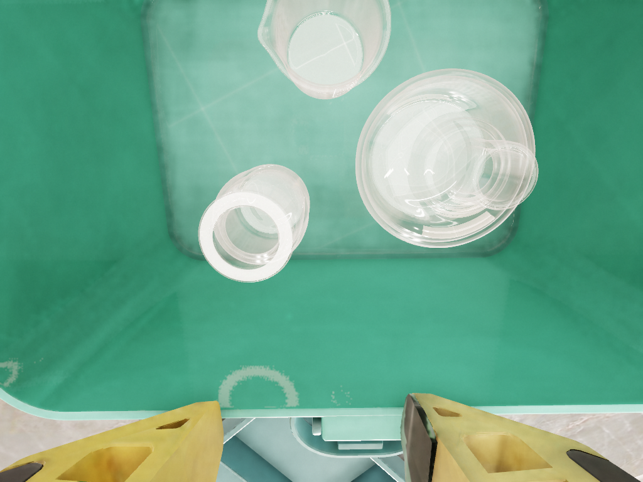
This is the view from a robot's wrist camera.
line length the clear glass flask at <459, 164> to the clear bottle at <236, 225> (millimeters): 115
nearest to cam (the clear bottle at <236, 225>|the clear glass flask at <459, 164>): clear glass flask
pixel <540, 162> to pixel <507, 17> straight line (millimeters): 75
